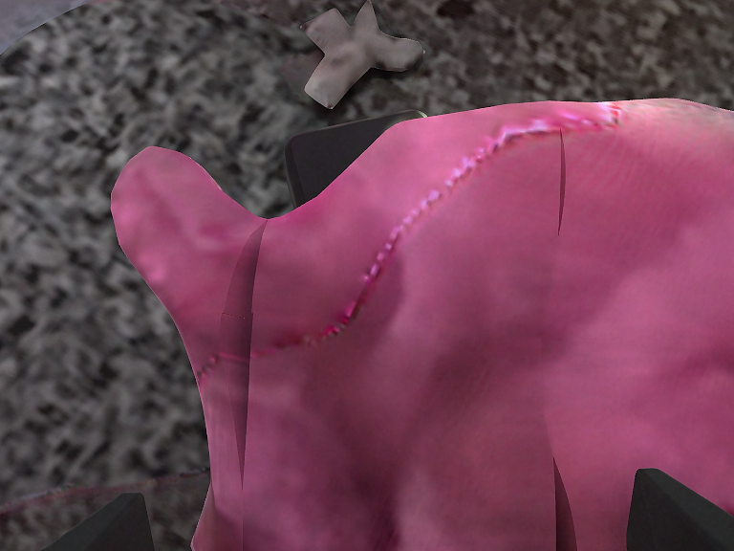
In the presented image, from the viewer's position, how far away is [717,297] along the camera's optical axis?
0.143 metres

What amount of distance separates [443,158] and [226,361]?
0.054 meters

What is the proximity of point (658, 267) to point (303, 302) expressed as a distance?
0.065 metres

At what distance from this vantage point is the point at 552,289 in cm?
14.1

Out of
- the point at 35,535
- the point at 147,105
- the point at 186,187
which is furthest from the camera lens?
the point at 147,105

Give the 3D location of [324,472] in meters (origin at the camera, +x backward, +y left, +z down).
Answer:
(-0.137, 0.007, 0.035)

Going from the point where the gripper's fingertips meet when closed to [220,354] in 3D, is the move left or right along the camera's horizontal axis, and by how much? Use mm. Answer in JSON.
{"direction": "left", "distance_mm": 30}

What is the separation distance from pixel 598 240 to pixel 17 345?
0.707 feet

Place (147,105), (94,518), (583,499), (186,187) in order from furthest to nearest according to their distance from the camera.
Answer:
1. (147,105)
2. (186,187)
3. (583,499)
4. (94,518)

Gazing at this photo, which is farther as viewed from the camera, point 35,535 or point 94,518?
point 35,535

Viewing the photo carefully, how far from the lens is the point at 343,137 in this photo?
275mm

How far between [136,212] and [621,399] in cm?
10.0

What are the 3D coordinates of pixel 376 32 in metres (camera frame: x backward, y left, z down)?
(-0.307, -0.004, -0.096)

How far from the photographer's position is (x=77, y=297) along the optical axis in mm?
282

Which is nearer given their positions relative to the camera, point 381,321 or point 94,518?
point 94,518

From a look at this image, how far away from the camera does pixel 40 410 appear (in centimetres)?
26.8

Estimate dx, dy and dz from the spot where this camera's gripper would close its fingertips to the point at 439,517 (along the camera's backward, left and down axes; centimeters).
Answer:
(-2.0, -0.9, 0.7)

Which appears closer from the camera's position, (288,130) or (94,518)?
(94,518)

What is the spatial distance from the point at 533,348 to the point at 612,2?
249mm

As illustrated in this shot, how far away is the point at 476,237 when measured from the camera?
0.141 meters

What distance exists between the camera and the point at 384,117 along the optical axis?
279 millimetres

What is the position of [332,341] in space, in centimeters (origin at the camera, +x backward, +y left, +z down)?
(-13.8, 0.6, 1.2)

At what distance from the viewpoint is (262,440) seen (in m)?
0.138

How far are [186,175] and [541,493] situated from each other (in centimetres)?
8.9

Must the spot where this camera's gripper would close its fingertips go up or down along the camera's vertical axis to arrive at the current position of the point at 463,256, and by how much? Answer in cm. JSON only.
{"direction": "up", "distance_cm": 3.8}

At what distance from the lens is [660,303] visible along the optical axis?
0.143 metres

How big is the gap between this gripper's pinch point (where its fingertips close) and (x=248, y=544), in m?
0.037
